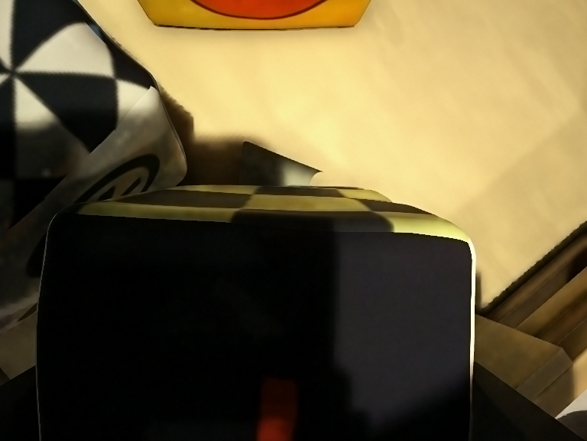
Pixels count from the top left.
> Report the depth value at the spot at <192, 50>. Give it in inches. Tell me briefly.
6.0 in or so.
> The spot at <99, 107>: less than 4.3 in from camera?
yes
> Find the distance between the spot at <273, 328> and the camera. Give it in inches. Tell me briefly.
Around 2.6 in.
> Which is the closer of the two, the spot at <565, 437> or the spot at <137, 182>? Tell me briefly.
The spot at <565, 437> is nearer the lens.
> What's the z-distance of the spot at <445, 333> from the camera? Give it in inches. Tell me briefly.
Estimated at 2.7 in.
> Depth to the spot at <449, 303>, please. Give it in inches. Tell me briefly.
Close to 2.7 in.
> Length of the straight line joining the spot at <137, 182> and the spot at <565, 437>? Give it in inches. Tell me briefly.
About 3.9 in.
